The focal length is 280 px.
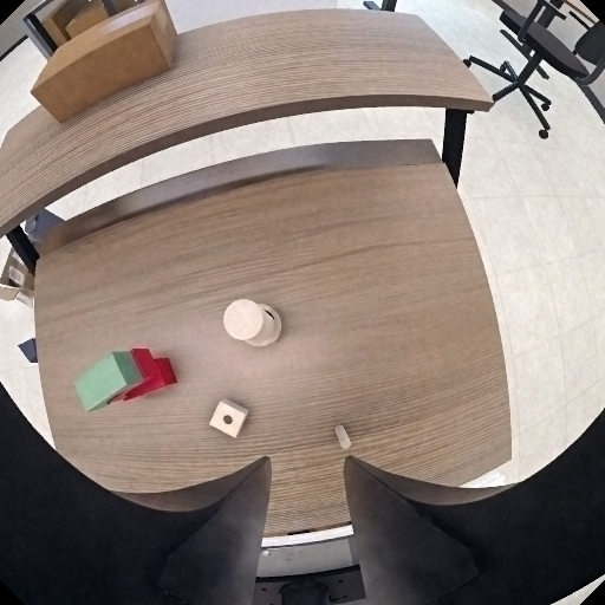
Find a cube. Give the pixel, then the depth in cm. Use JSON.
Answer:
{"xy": [233, 412], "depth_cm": 25.9}

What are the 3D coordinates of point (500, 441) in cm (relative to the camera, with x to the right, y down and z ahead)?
(24.9, 17.5, 26.5)

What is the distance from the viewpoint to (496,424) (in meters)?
0.27

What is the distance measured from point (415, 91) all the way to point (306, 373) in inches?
11.50

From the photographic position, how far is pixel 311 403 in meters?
0.28

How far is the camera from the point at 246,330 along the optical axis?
0.642 ft

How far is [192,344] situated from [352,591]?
0.39 metres

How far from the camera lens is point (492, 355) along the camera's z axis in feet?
0.92

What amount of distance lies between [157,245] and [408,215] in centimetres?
30.0

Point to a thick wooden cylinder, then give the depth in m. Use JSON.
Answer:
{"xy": [247, 326], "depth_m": 0.196}

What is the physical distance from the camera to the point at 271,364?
0.28 m

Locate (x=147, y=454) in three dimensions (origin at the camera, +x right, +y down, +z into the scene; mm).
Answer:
(-184, 180, 267)

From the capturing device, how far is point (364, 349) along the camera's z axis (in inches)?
11.21

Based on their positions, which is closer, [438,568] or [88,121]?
[438,568]

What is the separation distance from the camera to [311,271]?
0.30 m

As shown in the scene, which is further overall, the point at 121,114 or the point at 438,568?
the point at 121,114

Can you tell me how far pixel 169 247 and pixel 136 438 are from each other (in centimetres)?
23.3

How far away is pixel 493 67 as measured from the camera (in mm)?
912

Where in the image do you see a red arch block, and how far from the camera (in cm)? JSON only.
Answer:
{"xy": [166, 377], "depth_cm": 25.8}

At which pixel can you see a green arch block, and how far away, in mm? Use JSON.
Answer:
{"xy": [93, 388], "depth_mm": 192}

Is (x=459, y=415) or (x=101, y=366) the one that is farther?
(x=459, y=415)

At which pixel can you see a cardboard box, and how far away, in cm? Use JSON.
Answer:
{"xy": [73, 83], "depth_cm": 15.3}
